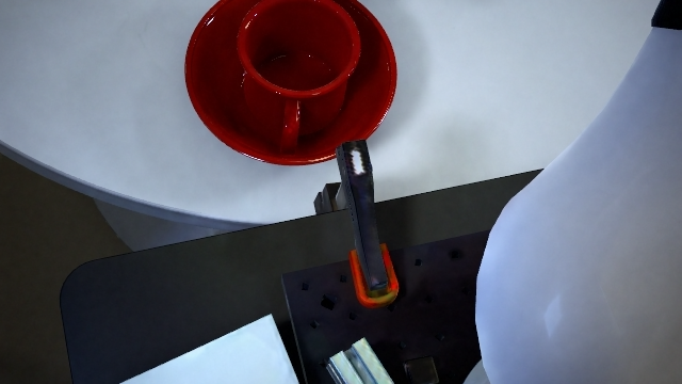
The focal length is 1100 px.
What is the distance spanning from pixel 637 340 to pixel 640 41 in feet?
2.34

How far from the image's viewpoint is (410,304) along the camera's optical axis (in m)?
0.71

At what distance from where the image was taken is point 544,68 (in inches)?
36.68

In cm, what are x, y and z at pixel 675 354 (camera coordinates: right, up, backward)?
(8.6, -4.2, -28.2)

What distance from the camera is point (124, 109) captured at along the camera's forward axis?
0.88 m

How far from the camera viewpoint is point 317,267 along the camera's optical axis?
0.71m

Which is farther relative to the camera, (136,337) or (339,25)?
(339,25)

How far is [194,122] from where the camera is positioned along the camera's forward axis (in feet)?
2.90

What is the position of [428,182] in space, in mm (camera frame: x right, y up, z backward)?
(70, 7, -881)

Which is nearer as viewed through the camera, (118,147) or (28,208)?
(118,147)

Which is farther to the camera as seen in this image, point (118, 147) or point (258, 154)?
point (118, 147)

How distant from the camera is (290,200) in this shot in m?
0.87

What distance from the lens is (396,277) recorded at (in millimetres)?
714

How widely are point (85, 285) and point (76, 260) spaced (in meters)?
0.92

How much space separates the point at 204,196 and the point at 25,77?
0.585ft

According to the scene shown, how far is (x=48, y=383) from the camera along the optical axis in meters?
1.52

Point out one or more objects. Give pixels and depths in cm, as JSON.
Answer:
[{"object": "red mug", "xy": [313, 64], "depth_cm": 90.5}]

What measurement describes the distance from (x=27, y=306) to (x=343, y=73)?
35.74 inches
